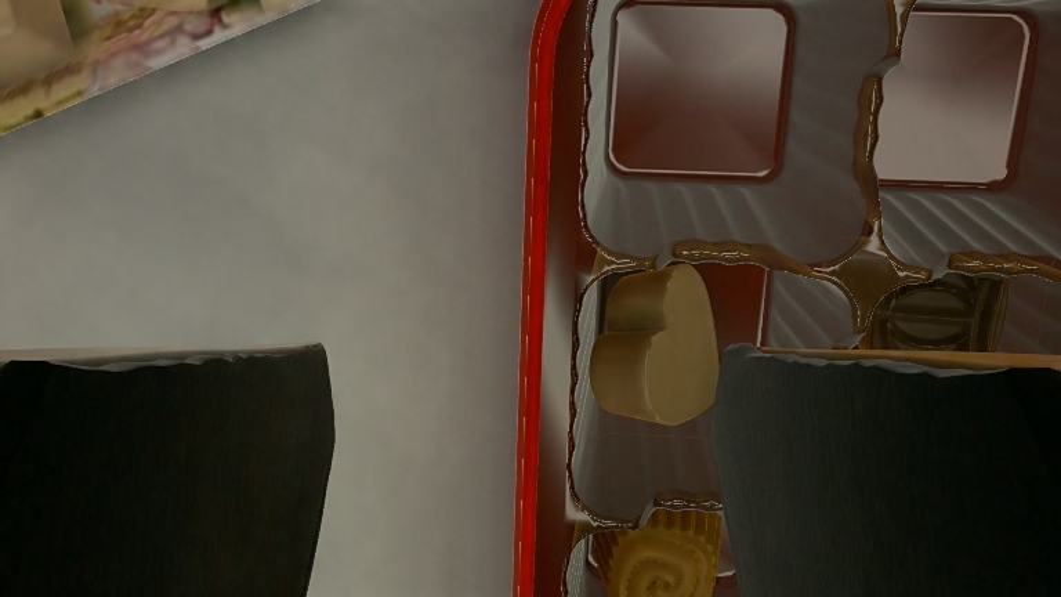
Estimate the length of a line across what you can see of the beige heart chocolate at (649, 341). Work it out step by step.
Physical span ≈ 2.8 cm
Endpoints: (640, 273), (662, 424)
Span in pixels = sqrt((662 - 640)^2 + (424 - 273)^2) = 153 px
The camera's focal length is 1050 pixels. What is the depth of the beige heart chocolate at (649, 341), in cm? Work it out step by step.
Depth = focal length * physical span / span in pixels = 1050 * 2.8 / 153 = 19.2 cm
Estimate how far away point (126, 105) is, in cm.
20.4
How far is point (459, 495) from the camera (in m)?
0.223
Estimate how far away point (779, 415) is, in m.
0.077
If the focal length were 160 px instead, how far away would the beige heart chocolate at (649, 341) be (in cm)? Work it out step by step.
Depth = focal length * physical span / span in pixels = 160 * 2.8 / 153 = 2.9 cm
